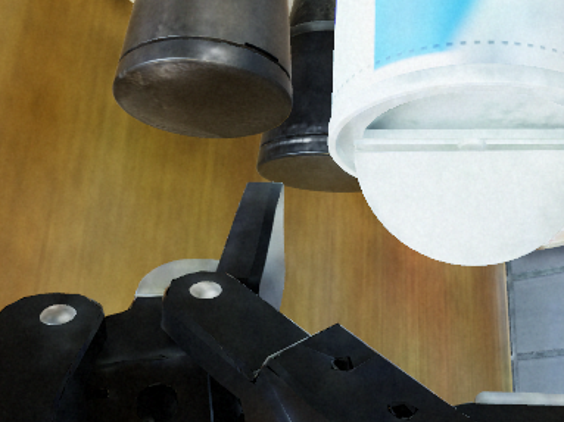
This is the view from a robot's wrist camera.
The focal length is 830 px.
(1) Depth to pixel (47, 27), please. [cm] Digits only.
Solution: 30.9
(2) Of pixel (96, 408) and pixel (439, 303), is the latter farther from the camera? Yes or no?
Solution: yes
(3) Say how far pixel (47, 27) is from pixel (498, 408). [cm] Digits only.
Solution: 25.5
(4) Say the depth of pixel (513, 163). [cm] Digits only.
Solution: 21.8
